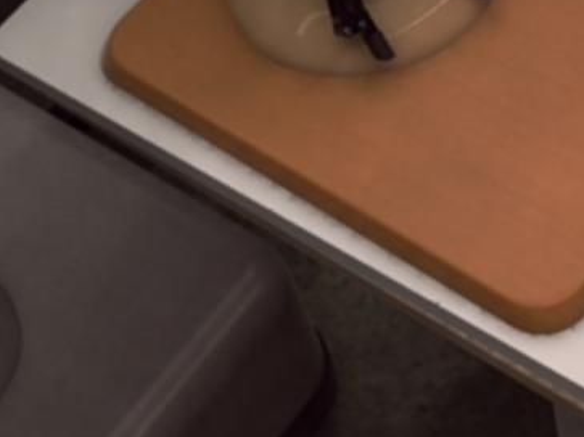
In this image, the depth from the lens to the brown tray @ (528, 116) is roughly 1.01 meters.
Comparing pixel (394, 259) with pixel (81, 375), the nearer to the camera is pixel (394, 259).
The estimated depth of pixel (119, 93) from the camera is 1.11 meters.
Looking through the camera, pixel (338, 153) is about 1.03 meters away.
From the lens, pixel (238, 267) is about 1.46 meters away.
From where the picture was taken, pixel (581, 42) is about 1.03 meters away.
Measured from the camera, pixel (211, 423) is 1.44 meters away.
